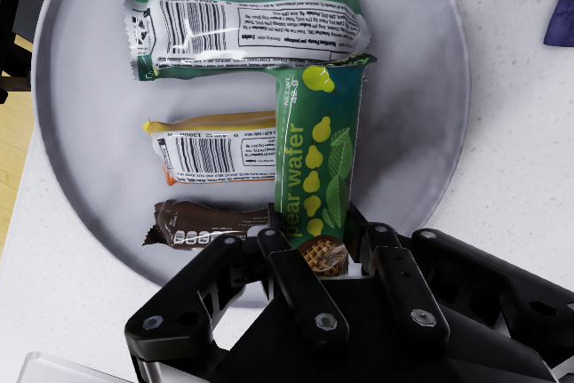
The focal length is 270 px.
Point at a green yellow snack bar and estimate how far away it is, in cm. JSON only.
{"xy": [320, 194], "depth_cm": 14.5}
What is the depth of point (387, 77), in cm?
17.0
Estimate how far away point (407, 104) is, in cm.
17.5
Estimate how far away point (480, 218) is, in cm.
21.0
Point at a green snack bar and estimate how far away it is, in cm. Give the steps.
Location: (173, 44)
Opposite edges: (126, 33), (371, 33)
Size in pixels = 371 − 126 = 245 px
Real size ≈ 13.7 cm
Distance from the camera = focal length × real size ÷ size in pixels = 270 × 13.7 ÷ 245 = 15.1 cm
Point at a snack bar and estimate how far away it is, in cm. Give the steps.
Location: (204, 147)
Opposite edges: (208, 114), (212, 182)
Size in pixels = √((212 − 208)² + (182 − 114)²) = 68 px
Real size ≈ 4.2 cm
Distance from the camera = focal length × real size ÷ size in pixels = 270 × 4.2 ÷ 68 = 16.7 cm
